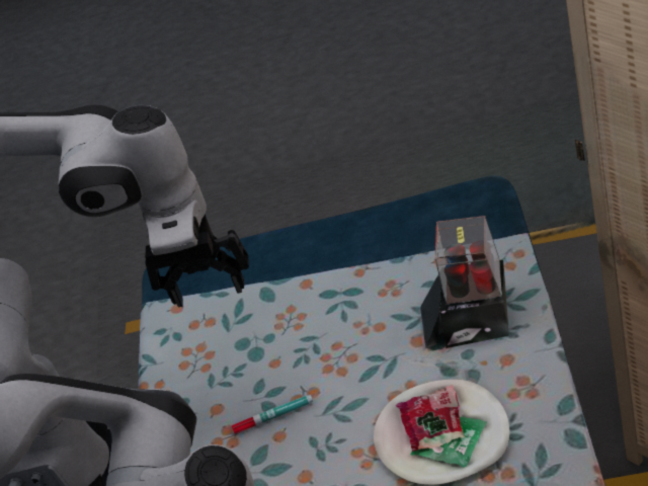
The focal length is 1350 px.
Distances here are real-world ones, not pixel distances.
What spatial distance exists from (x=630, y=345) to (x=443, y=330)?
605mm

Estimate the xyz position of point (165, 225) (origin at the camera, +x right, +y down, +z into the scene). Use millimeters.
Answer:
(-218, -24, 1848)

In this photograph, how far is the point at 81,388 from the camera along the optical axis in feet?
5.151

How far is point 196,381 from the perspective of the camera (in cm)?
232.2

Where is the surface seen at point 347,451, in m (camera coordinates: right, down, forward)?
(0.038, 0.329, 2.129)

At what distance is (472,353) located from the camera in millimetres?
2220

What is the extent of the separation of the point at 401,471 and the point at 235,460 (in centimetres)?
55.2

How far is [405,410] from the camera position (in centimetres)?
214.2

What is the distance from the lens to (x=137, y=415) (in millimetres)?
1608

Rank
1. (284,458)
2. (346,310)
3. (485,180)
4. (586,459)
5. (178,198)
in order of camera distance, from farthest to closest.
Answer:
1. (485,180)
2. (346,310)
3. (284,458)
4. (586,459)
5. (178,198)

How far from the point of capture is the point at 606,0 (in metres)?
2.110

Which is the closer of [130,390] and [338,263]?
[130,390]

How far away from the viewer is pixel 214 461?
1.550m

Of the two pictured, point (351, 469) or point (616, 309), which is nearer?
point (351, 469)

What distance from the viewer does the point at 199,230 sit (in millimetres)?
1903

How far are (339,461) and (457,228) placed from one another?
0.417m

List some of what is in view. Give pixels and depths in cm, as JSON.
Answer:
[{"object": "red snack packet", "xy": [440, 406], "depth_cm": 212.1}, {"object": "white plate", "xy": [393, 451], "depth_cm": 209.9}, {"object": "green snack packet", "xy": [458, 454], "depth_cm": 206.0}, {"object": "clear plastic box", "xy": [470, 287], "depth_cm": 217.8}, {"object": "black box", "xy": [458, 331], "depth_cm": 222.2}, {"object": "green marker", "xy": [298, 403], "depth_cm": 221.1}]

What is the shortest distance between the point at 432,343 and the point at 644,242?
47.0 centimetres
